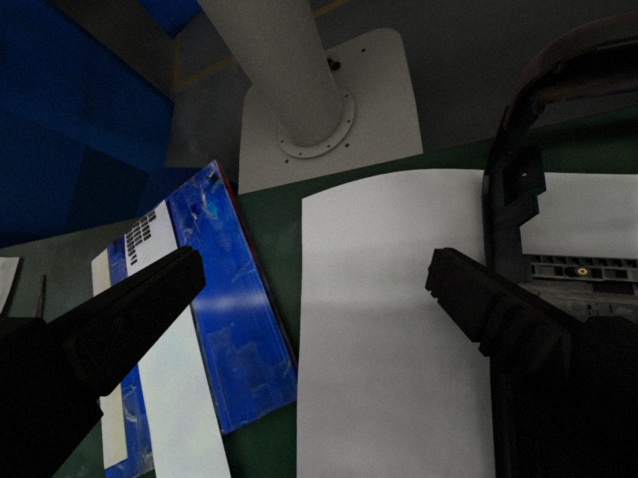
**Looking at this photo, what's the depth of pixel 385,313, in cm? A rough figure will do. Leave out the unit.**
11

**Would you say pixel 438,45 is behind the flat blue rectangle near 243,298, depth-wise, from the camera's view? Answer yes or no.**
Yes.

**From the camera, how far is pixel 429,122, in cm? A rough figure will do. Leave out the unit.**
80

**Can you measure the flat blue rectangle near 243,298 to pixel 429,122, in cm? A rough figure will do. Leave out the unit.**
97

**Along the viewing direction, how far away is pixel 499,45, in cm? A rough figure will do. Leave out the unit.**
77

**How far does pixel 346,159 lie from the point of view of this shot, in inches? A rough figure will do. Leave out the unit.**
21

